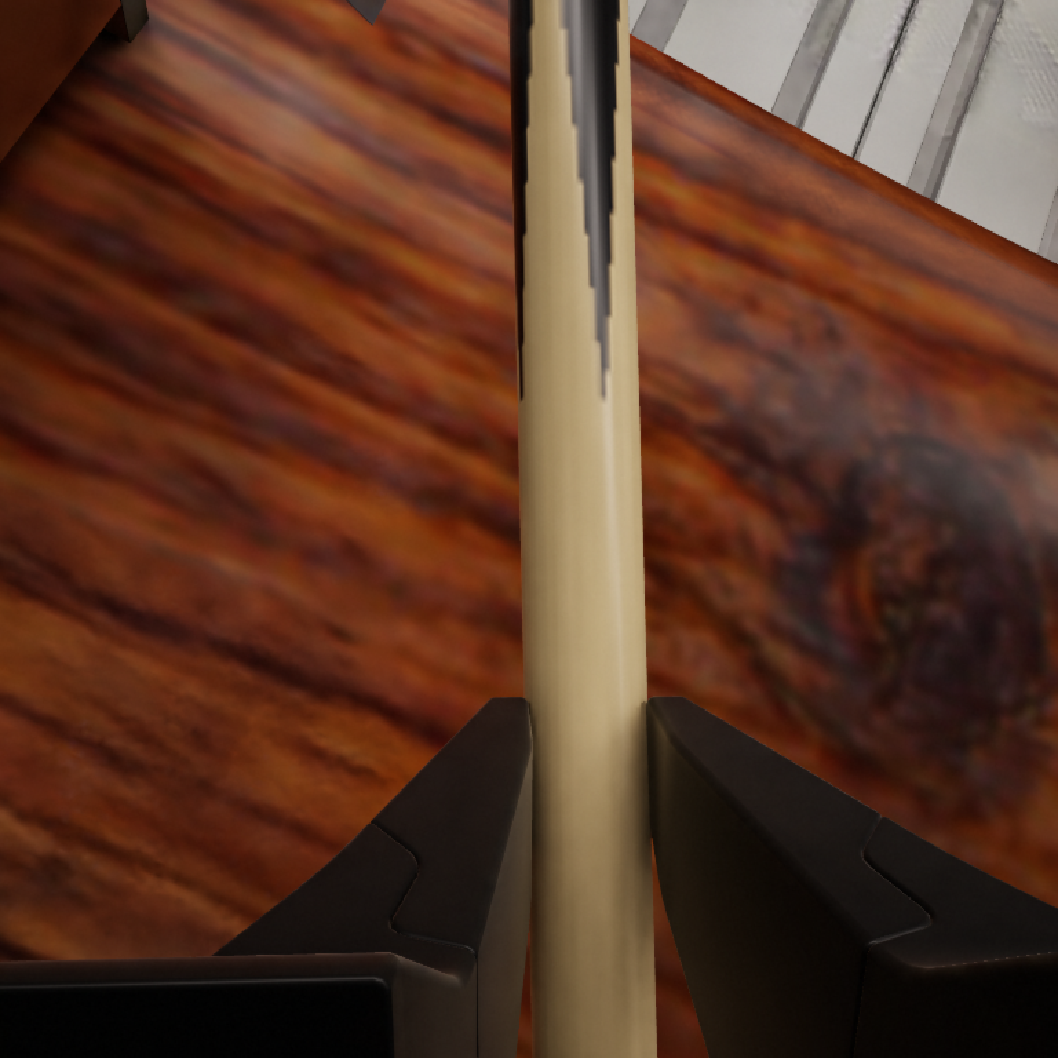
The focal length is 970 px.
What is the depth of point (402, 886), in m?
0.063
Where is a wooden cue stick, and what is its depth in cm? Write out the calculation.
Pixel: (593, 375)
Edge pixels: (520, 530), (643, 527)
Apparent span = √((643 − 520)² + (530 − 527)²) = 123 px
Actual span ≈ 1.4 cm
Depth = focal length × actual span ÷ apparent span = 970 × 1.4 ÷ 123 = 11.0 cm
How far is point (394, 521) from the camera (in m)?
0.198
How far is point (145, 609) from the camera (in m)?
0.183
